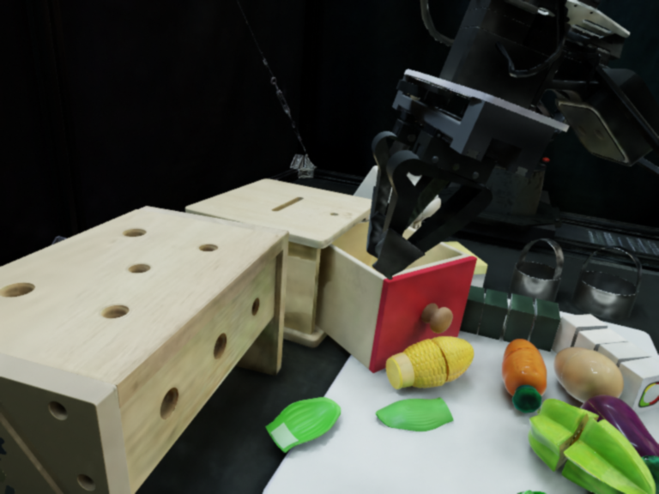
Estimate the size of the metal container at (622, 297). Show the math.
Actual size ≈ 8.5 cm
Edges: (597, 316), (620, 246)
Size in pixels = √((620 - 597)² + (316 - 246)²) = 74 px
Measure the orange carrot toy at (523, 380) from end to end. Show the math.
Actual size ≈ 5.3 cm
Edges: (523, 348), (523, 412)
Size in pixels = 412 - 348 = 64 px
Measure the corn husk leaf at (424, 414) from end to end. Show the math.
Actual size ≈ 5.7 cm
Edges: (377, 417), (451, 413)
Size in pixels = √((451 - 377)² + (417 - 413)²) = 74 px
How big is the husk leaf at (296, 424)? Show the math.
Actual size ≈ 5.5 cm
Edges: (272, 438), (336, 403)
Size in pixels = √((336 - 272)² + (438 - 403)²) = 73 px
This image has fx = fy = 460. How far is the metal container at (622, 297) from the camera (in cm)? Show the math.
Distance from the camera = focal length · actual size / size in pixels = 460 · 8.5 / 74 = 52.8 cm
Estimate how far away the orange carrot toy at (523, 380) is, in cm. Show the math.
Distance from the camera = focal length · actual size / size in pixels = 460 · 5.3 / 64 = 38.1 cm
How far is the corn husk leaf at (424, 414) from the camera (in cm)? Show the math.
Distance from the camera = focal length · actual size / size in pixels = 460 · 5.7 / 74 = 35.4 cm
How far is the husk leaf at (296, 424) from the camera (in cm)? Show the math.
Distance from the camera = focal length · actual size / size in pixels = 460 · 5.5 / 73 = 34.7 cm
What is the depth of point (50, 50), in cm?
44.2
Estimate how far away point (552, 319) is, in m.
0.44
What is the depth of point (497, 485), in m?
0.30
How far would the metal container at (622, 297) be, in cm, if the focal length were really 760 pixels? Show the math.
Distance from the camera = focal length · actual size / size in pixels = 760 · 8.5 / 74 = 87.3 cm
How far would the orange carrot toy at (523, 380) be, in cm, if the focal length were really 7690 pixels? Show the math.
Distance from the camera = focal length · actual size / size in pixels = 7690 · 5.3 / 64 = 636.8 cm
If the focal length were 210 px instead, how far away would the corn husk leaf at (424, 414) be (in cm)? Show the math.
Distance from the camera = focal length · actual size / size in pixels = 210 · 5.7 / 74 = 16.2 cm
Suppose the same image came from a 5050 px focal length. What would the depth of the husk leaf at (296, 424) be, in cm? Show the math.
Distance from the camera = focal length · actual size / size in pixels = 5050 · 5.5 / 73 = 380.5 cm
